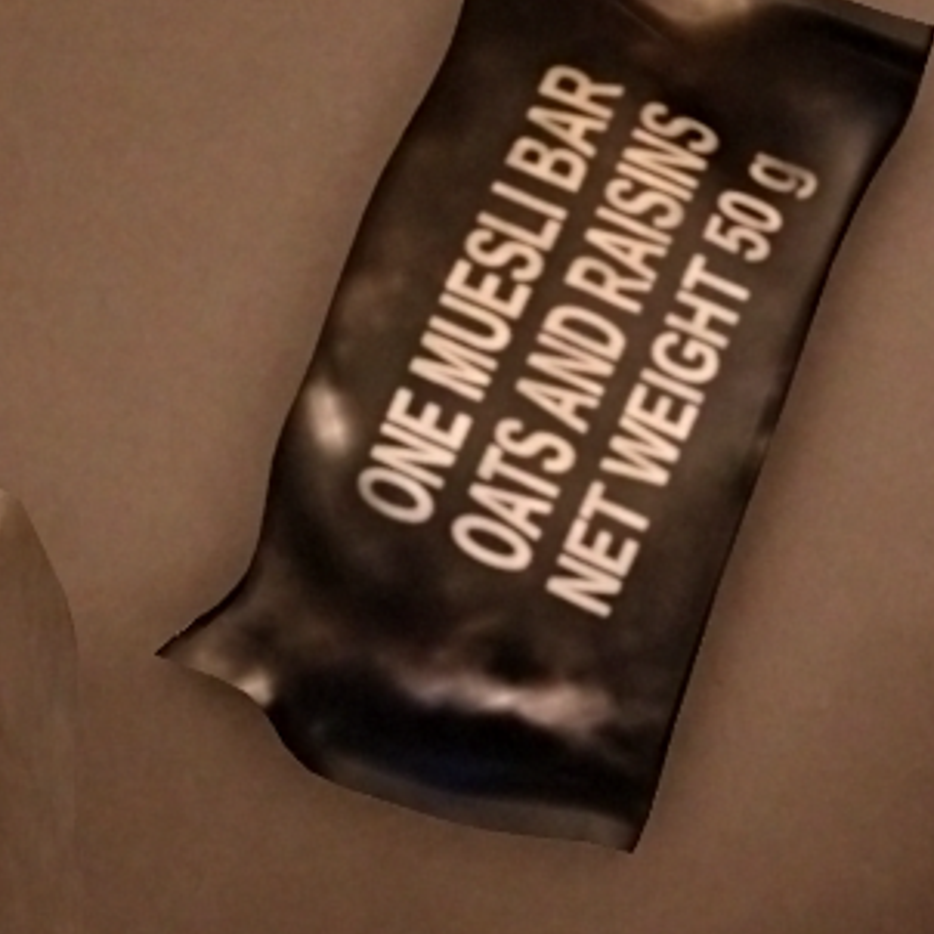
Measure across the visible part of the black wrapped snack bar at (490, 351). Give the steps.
Real size ≈ 5.8 cm
Opposite edges: (334, 293), (766, 454)
Size in pixels = √((766 − 334)² + (454 − 293)²) = 461 px
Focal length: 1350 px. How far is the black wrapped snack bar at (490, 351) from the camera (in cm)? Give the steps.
Depth = focal length × real size / size in pixels = 1350 × 5.8 / 461 = 17.0 cm
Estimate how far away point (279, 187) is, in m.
0.188
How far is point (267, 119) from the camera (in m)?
0.189
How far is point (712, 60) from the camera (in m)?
0.182
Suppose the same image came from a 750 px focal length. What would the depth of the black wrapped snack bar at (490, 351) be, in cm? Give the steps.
Depth = focal length × real size / size in pixels = 750 × 5.8 / 461 = 9.4 cm
